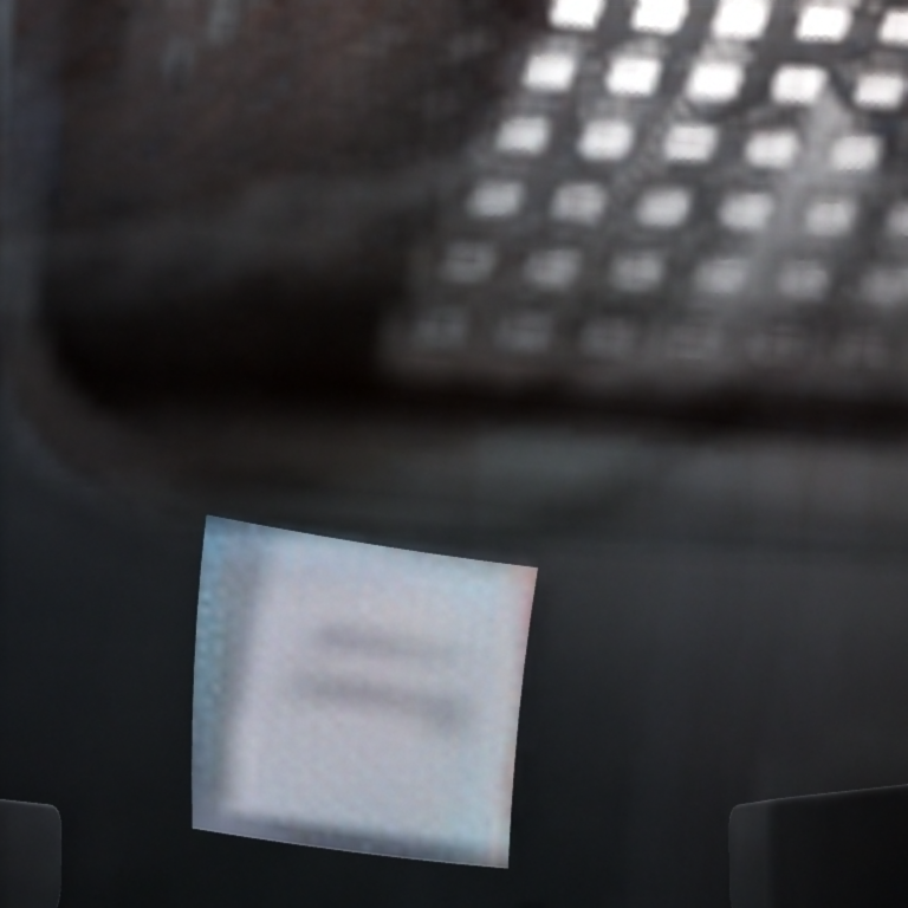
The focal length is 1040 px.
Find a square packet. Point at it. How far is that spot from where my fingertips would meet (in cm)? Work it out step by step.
Where the fingertips would meet: at (395, 845), depth ≈ 10.8 cm
Square packet: at (370, 663), depth ≈ 15.6 cm
Forward = object depth - fingertip depth = 15.6 - 10.8 = 4.8 cm
Right of the fingertips ≈ -0.6 cm
Down from the fingertips ≈ -0.9 cm
Straight-line distance = √(forward² + right² + down²) = √(4.8² + (-0.6)² + (-0.9)²) = 4.9 cm
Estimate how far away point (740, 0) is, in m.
0.16
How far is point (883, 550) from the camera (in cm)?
16.1
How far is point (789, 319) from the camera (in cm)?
16.0
